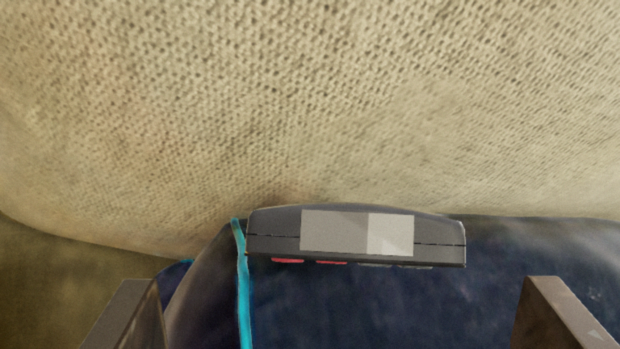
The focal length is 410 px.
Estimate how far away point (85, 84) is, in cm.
15.7
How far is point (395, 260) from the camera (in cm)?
8.7
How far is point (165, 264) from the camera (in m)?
0.38
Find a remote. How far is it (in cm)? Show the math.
Location: (288, 227)
Endpoints: (247, 228), (464, 239)
Size in the image = √((464 - 247)² + (239 - 228)²) = 217 px
Actual size ≈ 4.7 cm
Depth = focal length × actual size / size in the image = 410 × 4.7 / 217 = 8.9 cm
